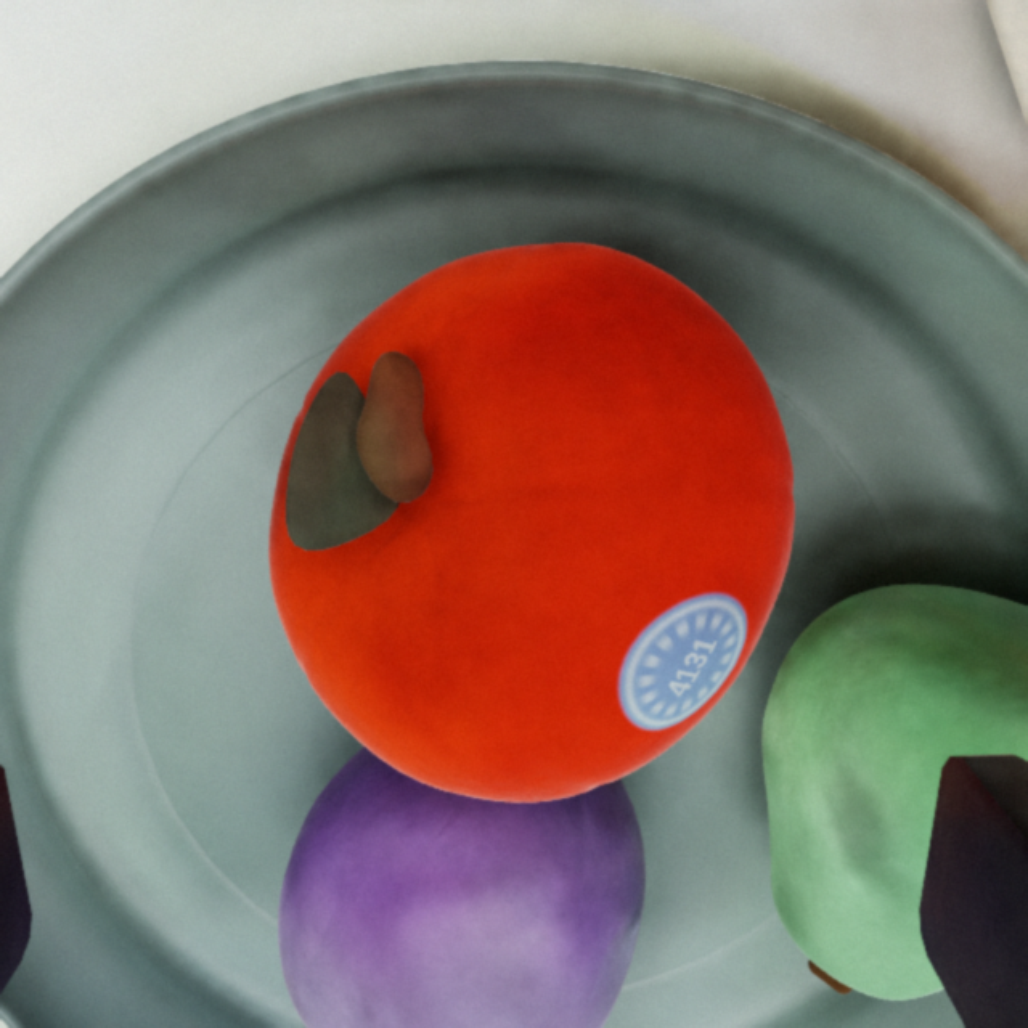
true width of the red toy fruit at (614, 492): 3.1 inches
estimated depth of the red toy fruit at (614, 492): 4.6 inches
